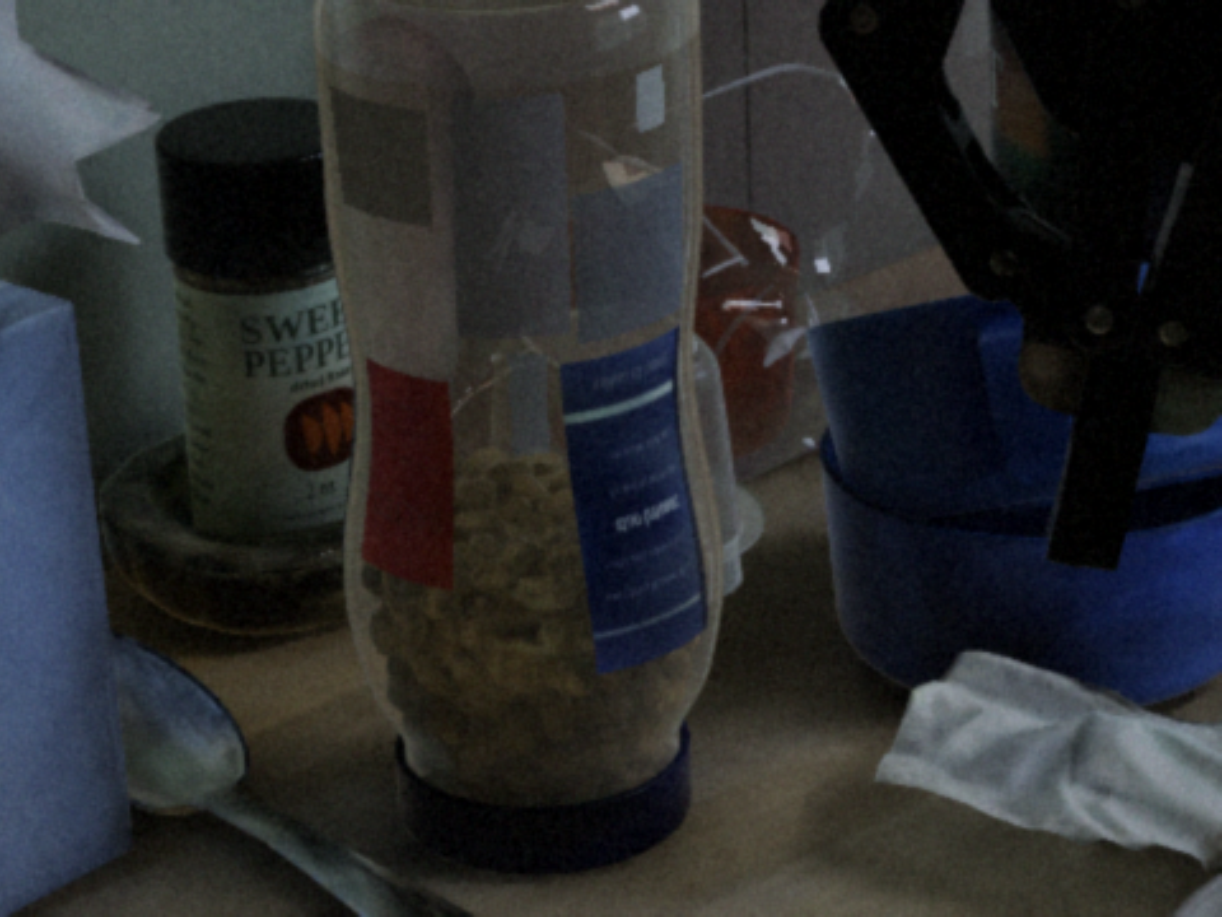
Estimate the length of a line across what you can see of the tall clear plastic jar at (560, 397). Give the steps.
Real size ≈ 7.2 cm
Edge pixels: (354, 407), (694, 392)
Size in the image = √((694 − 354)² + (407 − 392)²) = 340 px
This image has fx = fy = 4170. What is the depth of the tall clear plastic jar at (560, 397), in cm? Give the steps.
Distance = focal length × real size ÷ size in the image = 4170 × 7.2 ÷ 340 = 88.3 cm
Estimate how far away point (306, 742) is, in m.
0.97
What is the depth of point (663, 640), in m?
0.88
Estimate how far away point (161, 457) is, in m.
1.06
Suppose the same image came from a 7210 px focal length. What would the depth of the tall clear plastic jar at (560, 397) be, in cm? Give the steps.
Distance = focal length × real size ÷ size in the image = 7210 × 7.2 ÷ 340 = 152.7 cm
